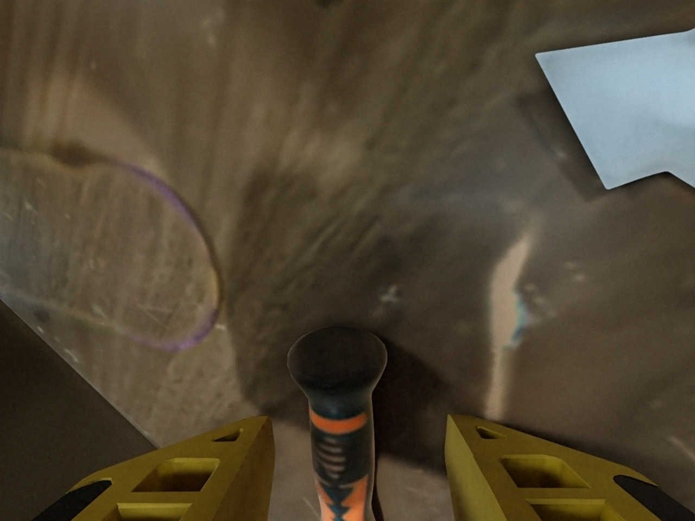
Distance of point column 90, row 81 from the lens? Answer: Close to 8.8 centimetres.
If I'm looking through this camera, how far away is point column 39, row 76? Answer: Maybe 9.2 centimetres.
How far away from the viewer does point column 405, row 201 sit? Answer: Maybe 7.2 centimetres.
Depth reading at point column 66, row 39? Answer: It's about 8.6 centimetres away.
